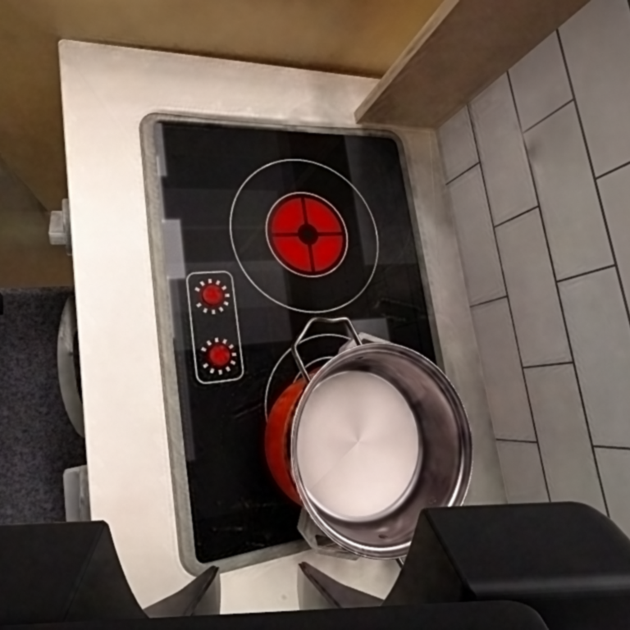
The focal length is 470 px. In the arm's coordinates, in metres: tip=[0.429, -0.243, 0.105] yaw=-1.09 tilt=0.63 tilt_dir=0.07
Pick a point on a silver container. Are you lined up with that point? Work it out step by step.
Silver container: at (379, 467)
Going straight down, the gripper lands at: (196, 506)
Offset right in the image: about 0.088 m
Offset up in the image: about 0.018 m
Image right, in the arm's axes = (cos(yaw), sin(yaw)) = (cos(-1.09), sin(-1.09)) = (0.462, -0.887)
Image up, in the arm's axes = (-sin(yaw), cos(yaw)) = (0.887, 0.462)
Move = offset right * image right + offset up * image up = 0.088 * (0.462, -0.887) + 0.018 * (0.887, 0.462) = (0.057, -0.070) m
Goal = tip + move = (0.429, -0.243) + (0.057, -0.070) = (0.486, -0.313) m
Distance to move = sqrt(0.057^2 + (-0.070)^2) = 0.090 m
Lined up (within 0.02 m)? 0.090 >= 0.02, so no
